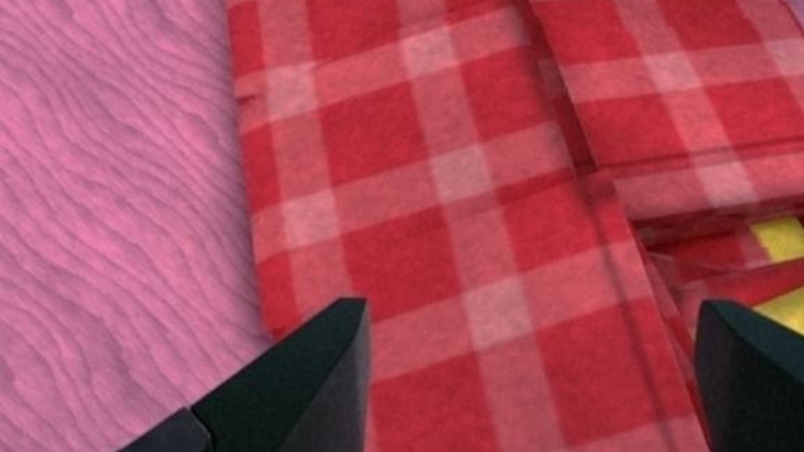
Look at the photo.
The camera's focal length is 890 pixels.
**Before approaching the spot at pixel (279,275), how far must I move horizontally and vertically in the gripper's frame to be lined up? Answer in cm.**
You'd move 5.2 cm left and 4.1 cm down.

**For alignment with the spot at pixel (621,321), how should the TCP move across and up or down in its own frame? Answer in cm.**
Move 2.6 cm right and 3.5 cm down.

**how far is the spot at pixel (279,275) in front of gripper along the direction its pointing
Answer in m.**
Looks like 0.100 m.

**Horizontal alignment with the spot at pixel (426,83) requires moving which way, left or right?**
I'd say left.

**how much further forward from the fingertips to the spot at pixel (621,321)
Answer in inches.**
2.6 in in the pointing direction.

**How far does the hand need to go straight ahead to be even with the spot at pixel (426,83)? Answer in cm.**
That'd be 13.6 cm.

